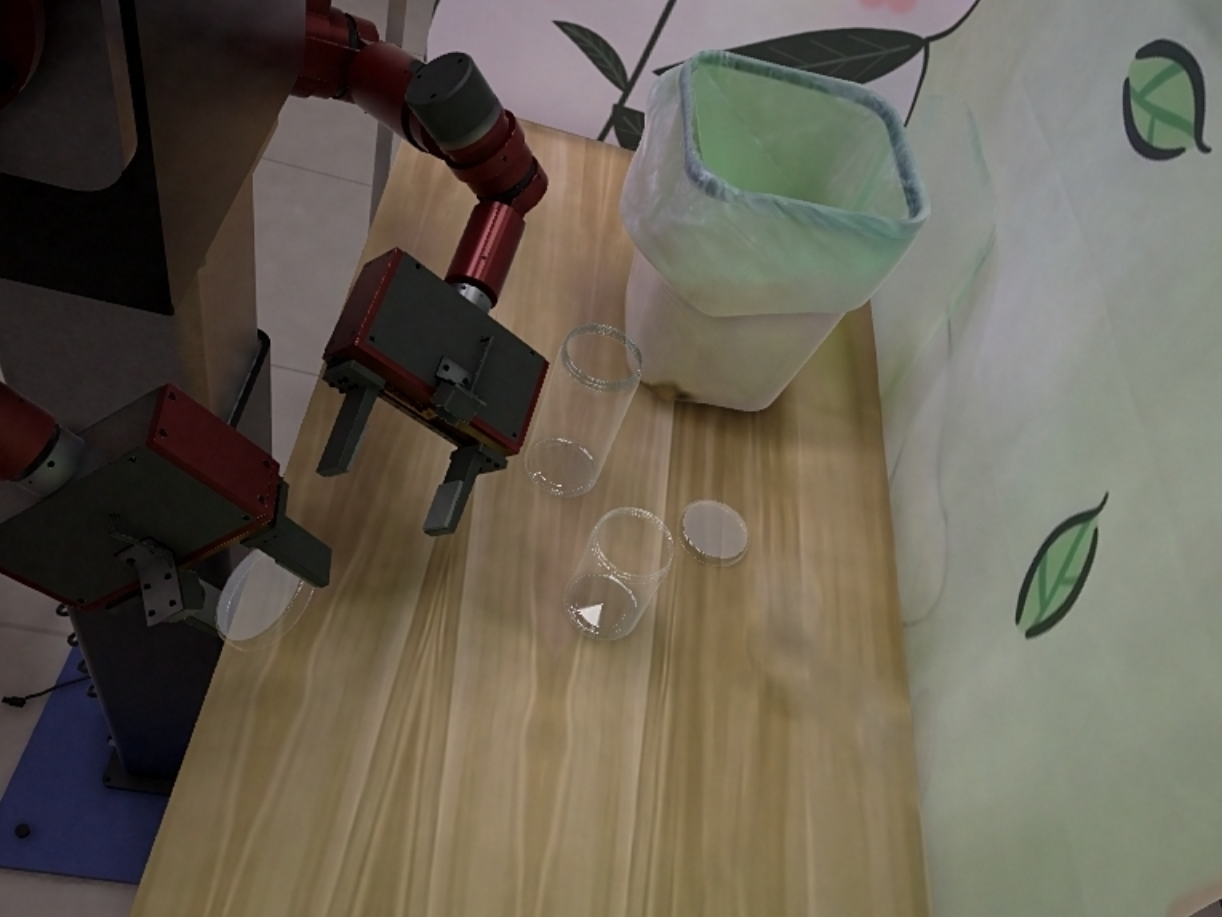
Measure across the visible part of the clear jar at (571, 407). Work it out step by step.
Physical size ≈ 7.0 cm
Edge pixels: (544, 398), (621, 424)
Size in the image = √((621 − 544)² + (424 − 398)²) = 81 px
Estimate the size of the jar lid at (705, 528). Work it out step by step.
Physical size ≈ 6.9 cm
Edge pixels: (680, 516), (746, 549)
Size in the image = √((746 − 680)² + (549 − 516)²) = 74 px
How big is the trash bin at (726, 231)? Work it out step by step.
Physical size ≈ 33.5 cm
Edge pixels: (726, 407), (807, 72)
Size in the image = √((807 − 726)² + (407 − 72)²) = 345 px
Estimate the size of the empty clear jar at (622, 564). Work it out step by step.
Physical size ≈ 12.0 cm
Edge pixels: (587, 636), (649, 512)
Size in the image = √((649 − 587)² + (636 − 512)²) = 139 px
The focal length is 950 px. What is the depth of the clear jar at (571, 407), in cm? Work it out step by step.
Depth = focal length × physical size / size in the image = 950 × 7.0 / 81 = 82.1 cm
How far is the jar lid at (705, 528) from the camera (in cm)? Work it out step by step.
Depth = focal length × physical size / size in the image = 950 × 6.9 / 74 = 88.6 cm
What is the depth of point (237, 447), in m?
0.536
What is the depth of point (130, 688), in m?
1.069
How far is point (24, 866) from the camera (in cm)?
119.9
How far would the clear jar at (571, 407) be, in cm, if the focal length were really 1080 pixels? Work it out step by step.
Depth = focal length × physical size / size in the image = 1080 × 7.0 / 81 = 93.3 cm
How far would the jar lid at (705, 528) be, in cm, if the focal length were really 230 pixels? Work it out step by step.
Depth = focal length × physical size / size in the image = 230 × 6.9 / 74 = 21.4 cm
